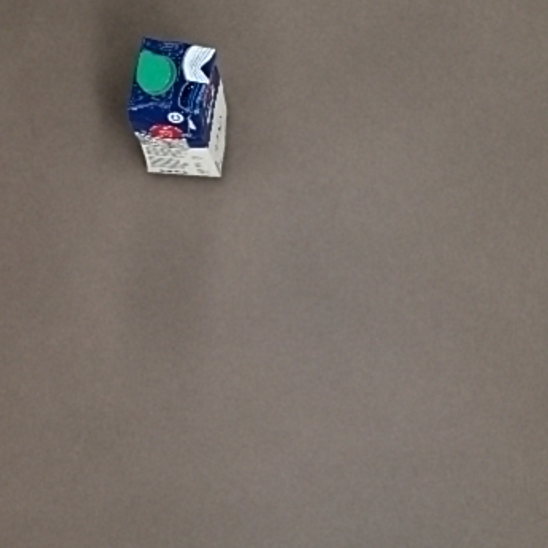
So how far away from us is the surface at <195, 40> in this picture? Tell me briefly.

That's 1.70 m.

So how far away from us is the surface at <454, 137> in this picture? Tell me briefly.

That's 1.70 m.

So how far away from us is the surface at <5, 391> in this picture? Tell me briefly.

That's 1.64 m.

So how far away from us is the surface at <437, 290> in this picture? Tell me briefly.

That's 1.68 m.

So how far away from us is the surface at <97, 274> in this picture? Tell me briefly.

That's 1.66 m.

So how far away from us is the surface at <419, 364> in this picture? Tell me briefly.

That's 1.67 m.

